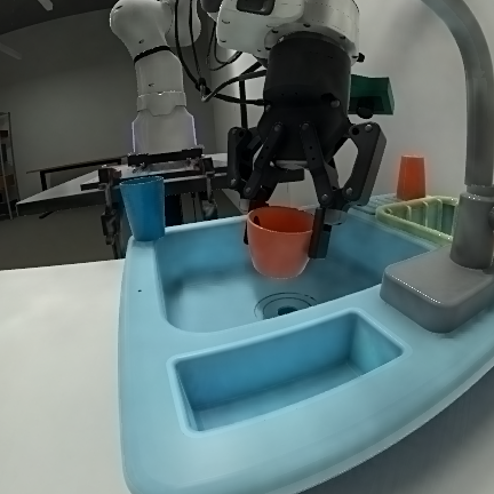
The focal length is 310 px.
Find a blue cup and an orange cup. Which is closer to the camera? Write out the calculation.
Blue cup: at (143, 209), depth ≈ 25.3 cm
Orange cup: at (279, 251), depth ≈ 21.8 cm
Comparison: 21.8 < 25.3
Closer to the camera: orange cup
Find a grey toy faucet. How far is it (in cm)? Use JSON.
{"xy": [469, 279], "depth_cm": 12.6}
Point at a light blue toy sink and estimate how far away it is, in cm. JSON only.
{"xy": [253, 372], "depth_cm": 13.1}
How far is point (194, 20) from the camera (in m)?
0.644
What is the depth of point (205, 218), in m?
0.537
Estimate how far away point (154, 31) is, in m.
0.569
